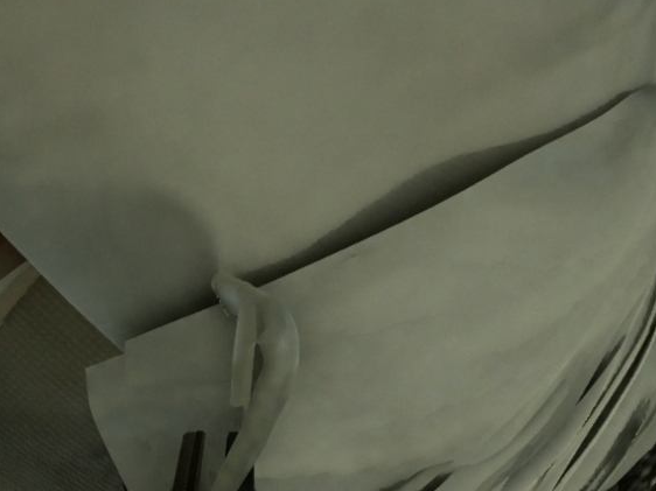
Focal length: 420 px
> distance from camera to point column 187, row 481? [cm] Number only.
8
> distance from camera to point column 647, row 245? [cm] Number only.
17
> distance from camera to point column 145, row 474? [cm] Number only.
13
